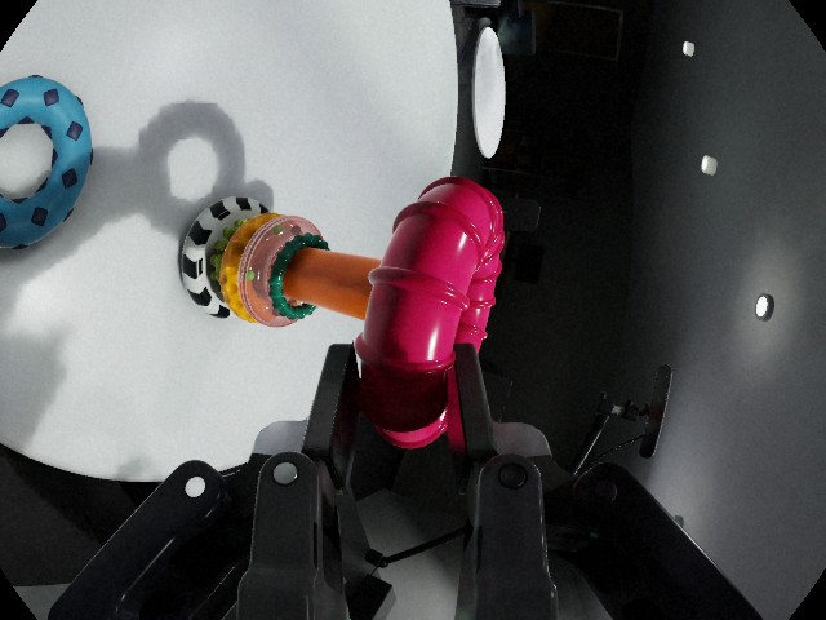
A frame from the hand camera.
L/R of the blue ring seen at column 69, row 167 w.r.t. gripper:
Left.
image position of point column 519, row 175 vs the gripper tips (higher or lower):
Higher.
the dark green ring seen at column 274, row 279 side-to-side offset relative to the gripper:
Left: 0.086 m.
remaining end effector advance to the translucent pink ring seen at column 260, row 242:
0.114 m.
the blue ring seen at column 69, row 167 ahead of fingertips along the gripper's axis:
0.055 m.
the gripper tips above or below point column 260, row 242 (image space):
Below.
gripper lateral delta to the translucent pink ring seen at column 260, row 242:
Left: 0.094 m.
